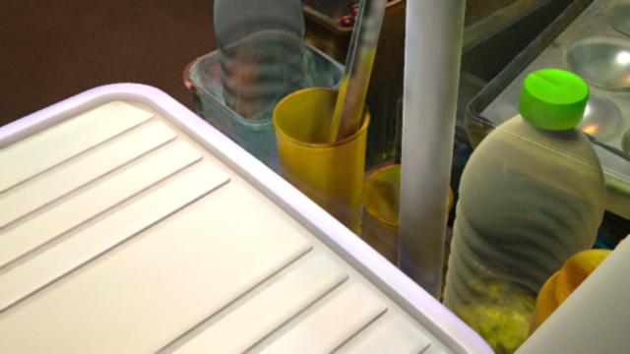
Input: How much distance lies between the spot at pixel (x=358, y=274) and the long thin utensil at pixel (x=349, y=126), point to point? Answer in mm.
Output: 112
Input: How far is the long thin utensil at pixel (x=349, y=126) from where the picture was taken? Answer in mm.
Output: 489
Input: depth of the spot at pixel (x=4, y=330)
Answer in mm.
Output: 395
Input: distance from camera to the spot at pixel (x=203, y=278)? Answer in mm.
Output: 418
